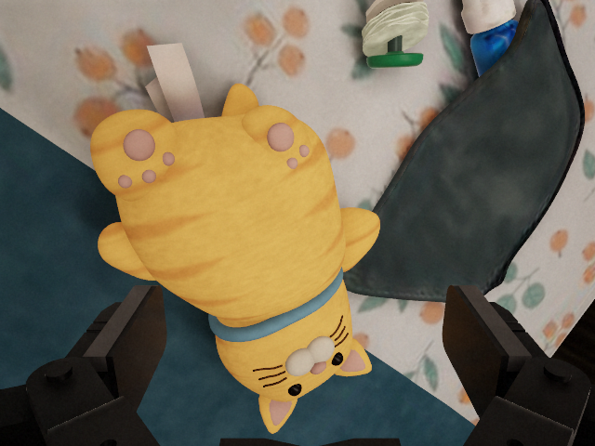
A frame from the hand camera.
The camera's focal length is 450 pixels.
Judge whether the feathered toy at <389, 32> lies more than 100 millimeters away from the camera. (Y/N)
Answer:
Y
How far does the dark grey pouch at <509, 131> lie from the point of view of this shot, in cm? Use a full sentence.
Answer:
The dark grey pouch at <509, 131> sits 34.0 centimeters from the camera.
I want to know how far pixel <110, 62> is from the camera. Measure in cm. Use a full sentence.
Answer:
Along the camera's viewing axis, pixel <110, 62> is 26.5 centimeters out.
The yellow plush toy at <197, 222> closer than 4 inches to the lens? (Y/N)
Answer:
N
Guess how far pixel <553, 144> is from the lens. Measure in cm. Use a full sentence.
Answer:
Pixel <553, 144> appears at a camera distance of 35.2 centimeters.
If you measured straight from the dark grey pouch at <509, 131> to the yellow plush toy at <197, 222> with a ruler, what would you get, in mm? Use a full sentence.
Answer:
The distance of the dark grey pouch at <509, 131> from the yellow plush toy at <197, 222> is about 250 millimeters.
